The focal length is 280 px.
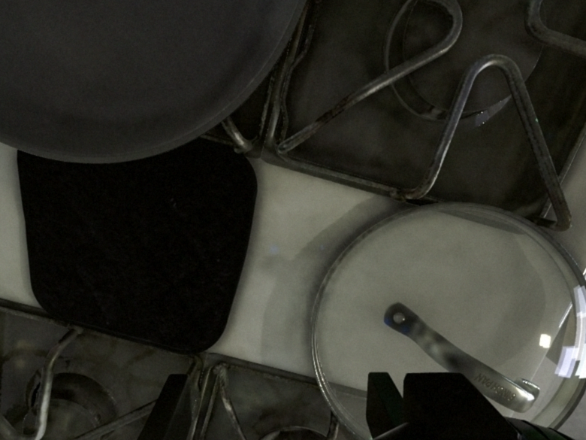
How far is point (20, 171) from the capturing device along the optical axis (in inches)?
7.71

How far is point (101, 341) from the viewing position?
0.851 ft

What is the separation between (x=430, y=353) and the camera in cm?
17.8

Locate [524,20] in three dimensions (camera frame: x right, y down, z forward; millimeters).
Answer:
(129, -112, 163)

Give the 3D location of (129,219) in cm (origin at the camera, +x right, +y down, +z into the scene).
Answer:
(-12.2, -0.1, 20.5)

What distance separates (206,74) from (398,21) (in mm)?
141

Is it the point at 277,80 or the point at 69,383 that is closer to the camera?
the point at 277,80

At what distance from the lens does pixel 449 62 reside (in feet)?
0.608

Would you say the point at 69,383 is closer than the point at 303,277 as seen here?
No

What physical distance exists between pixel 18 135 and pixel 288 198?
155 millimetres

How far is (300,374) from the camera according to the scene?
0.251 m

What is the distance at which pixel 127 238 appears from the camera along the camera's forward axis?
0.682ft

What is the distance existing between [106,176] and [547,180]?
293 millimetres

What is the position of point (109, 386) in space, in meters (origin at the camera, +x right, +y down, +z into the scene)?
(-0.177, 0.159, 0.266)

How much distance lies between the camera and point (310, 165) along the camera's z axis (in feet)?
0.679

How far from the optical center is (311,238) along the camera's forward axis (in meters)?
0.221

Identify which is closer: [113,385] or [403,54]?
[403,54]

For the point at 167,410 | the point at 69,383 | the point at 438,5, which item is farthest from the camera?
the point at 69,383

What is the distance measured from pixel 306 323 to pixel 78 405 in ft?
0.705

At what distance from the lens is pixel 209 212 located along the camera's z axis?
0.680 feet

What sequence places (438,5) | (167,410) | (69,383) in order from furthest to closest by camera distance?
(69,383) → (438,5) → (167,410)

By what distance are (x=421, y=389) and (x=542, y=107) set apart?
0.876 feet

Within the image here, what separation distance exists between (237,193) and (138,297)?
116mm
